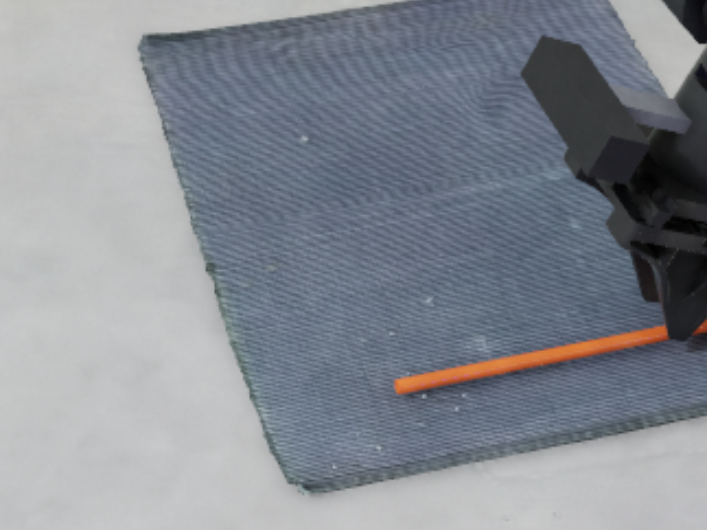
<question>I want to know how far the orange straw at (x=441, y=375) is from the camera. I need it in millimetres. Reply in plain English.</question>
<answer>Relative to the camera, the orange straw at (x=441, y=375) sits at a depth of 1122 millimetres.</answer>
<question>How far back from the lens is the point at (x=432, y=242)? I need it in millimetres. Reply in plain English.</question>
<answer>The depth of the point at (x=432, y=242) is 1221 millimetres.</answer>
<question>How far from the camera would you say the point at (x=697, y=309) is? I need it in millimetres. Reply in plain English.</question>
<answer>The point at (x=697, y=309) has a depth from the camera of 1119 millimetres.</answer>
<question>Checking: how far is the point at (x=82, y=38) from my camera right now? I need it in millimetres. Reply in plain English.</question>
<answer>The distance from the camera to the point at (x=82, y=38) is 1381 millimetres.</answer>
